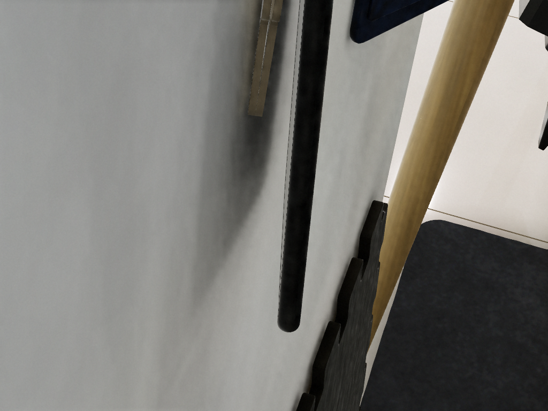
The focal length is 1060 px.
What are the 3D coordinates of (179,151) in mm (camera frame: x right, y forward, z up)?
(-20, 225, 12)

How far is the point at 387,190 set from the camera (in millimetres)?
1690

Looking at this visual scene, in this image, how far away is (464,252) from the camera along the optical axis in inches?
62.95

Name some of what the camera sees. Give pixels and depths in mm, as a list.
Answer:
- black mat (350, 346): 745 mm

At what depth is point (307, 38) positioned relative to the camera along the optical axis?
224mm

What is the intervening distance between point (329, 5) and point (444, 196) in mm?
1495

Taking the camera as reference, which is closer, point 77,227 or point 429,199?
point 77,227

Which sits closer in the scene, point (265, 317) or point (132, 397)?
point (132, 397)

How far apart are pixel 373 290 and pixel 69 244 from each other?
65.2cm

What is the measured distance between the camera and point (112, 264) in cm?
20.2

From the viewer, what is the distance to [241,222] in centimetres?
31.3

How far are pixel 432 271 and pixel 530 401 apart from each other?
250 mm

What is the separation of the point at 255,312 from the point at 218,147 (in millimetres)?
137

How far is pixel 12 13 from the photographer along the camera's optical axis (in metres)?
0.13

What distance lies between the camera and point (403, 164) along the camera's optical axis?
1.16m

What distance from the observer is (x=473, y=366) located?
1.44 metres

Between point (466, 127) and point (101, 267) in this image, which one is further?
point (466, 127)

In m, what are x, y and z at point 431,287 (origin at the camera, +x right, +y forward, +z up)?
(0.228, 1.542, -0.118)
